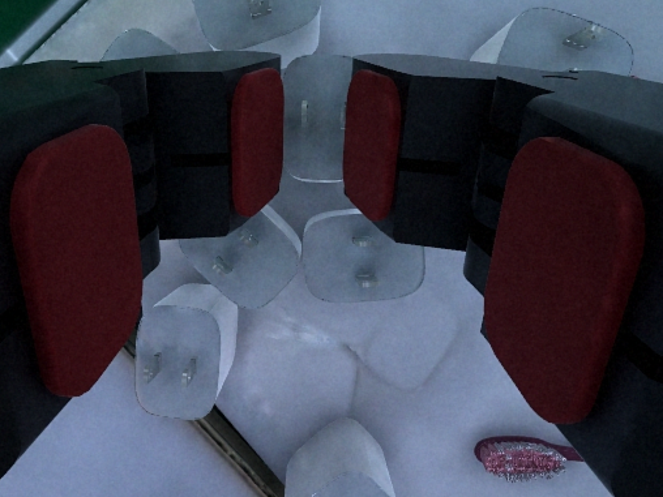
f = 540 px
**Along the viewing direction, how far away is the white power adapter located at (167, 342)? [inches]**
Around 7.2 inches

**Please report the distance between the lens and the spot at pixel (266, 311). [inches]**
Around 9.1 inches

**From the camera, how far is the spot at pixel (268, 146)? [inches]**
Around 5.3 inches

